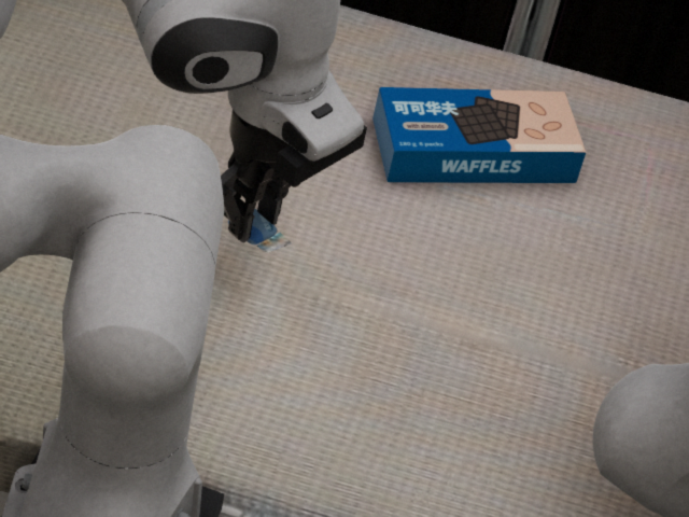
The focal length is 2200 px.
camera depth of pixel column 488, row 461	2.1 m.
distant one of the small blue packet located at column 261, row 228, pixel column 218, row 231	The small blue packet located at column 261, row 228.
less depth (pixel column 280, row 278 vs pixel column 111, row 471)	Pixel column 111, row 471.
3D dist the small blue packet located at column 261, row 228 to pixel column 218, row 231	0.4 m.
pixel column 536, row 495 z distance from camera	2.1 m.
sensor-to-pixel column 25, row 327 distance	2.1 m.
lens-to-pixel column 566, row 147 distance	2.3 m.
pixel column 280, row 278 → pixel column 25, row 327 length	0.3 m.
